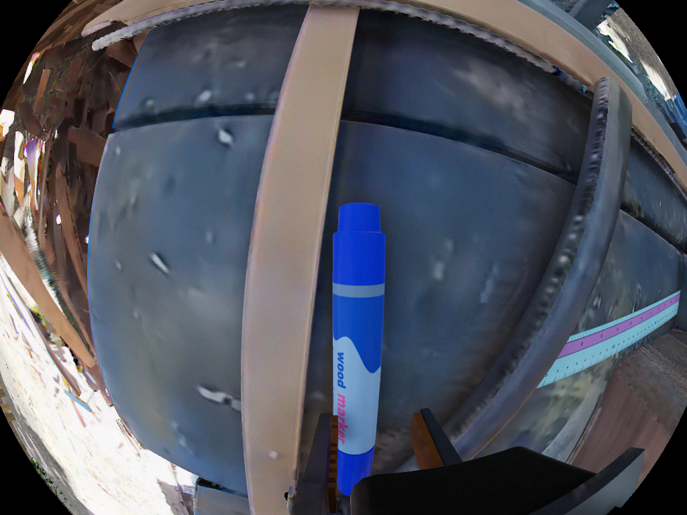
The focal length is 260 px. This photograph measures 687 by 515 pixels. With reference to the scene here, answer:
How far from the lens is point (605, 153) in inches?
2.79

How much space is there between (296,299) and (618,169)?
0.167 m

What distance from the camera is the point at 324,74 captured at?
3.51 inches

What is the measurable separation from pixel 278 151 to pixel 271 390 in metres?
0.097

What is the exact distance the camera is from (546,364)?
77 millimetres

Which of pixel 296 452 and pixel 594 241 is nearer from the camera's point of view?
pixel 594 241

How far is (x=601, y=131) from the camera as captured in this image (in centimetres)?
7.3

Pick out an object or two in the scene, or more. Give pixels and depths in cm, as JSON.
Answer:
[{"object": "blue marker", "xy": [357, 428], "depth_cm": 8.7}, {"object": "thin tan slat", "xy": [278, 316], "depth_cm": 9.4}]

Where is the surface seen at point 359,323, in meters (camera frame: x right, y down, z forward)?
(0.006, 0.022, 0.085)

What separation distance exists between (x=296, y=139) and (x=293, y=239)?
38 millimetres

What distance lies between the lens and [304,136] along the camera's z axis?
9.1cm

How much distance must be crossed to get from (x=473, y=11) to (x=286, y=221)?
151 mm

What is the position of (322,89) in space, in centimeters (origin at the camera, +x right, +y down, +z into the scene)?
(-0.9, -6.9, 9.0)

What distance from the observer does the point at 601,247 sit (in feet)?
0.239

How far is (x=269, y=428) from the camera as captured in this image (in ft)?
0.320

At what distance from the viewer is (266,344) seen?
9.5 cm
